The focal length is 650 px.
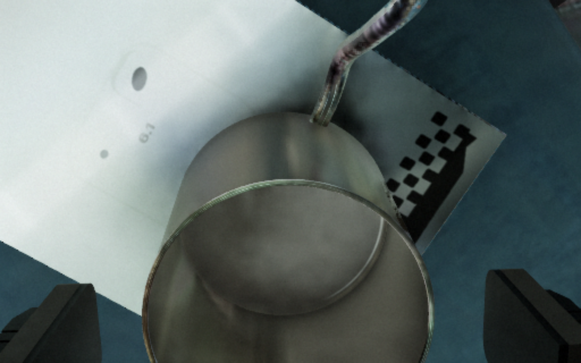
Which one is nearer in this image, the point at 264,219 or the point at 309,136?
the point at 309,136

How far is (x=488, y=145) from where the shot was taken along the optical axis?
215 mm

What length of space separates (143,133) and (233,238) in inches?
1.80

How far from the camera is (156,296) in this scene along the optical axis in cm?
15.7

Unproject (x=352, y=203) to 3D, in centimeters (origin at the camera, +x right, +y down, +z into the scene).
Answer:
(2.1, 0.7, 21.7)

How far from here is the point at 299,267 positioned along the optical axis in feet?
0.73

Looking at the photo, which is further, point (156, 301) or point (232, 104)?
point (232, 104)

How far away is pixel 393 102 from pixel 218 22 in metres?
0.06

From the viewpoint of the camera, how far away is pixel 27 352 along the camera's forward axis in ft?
0.35

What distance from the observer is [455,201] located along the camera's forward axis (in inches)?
8.62

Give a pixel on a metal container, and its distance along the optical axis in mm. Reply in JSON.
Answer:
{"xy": [326, 272], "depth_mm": 223}

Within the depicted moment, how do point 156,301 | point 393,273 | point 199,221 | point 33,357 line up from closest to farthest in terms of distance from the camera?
point 33,357 → point 156,301 → point 393,273 → point 199,221

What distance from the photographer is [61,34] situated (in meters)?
0.20

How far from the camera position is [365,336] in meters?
0.19

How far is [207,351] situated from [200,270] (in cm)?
4.6

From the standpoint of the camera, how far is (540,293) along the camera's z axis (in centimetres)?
12.6

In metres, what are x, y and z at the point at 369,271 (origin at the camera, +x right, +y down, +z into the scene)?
(0.027, 0.031, 0.221)

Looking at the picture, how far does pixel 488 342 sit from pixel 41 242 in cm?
14.9
